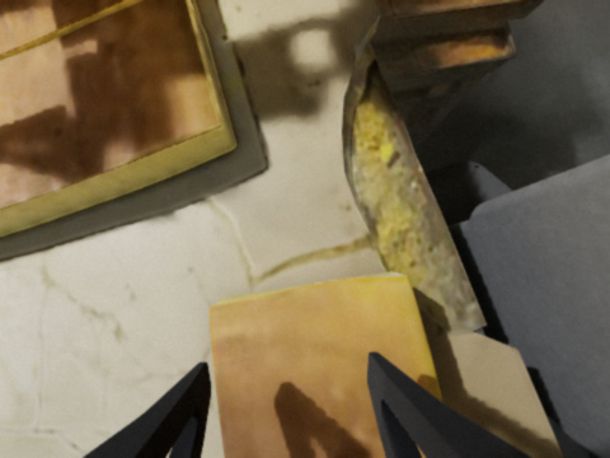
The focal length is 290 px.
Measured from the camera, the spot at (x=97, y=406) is 0.171 m away.
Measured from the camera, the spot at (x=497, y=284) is 0.256 m away.
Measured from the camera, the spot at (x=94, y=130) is 0.156 m away.
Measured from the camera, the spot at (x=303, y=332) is 0.143 m away.
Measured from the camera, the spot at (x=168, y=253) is 0.187 m away.
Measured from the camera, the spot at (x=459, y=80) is 0.583 m away.
